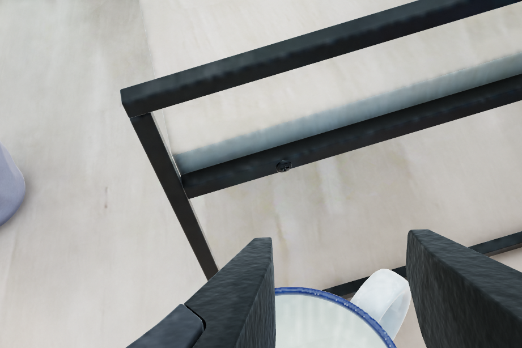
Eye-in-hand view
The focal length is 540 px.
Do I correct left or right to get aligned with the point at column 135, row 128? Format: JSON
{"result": "left"}

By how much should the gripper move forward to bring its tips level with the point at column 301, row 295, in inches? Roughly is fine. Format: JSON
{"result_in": 3}

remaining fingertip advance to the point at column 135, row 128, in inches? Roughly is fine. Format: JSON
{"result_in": 3}

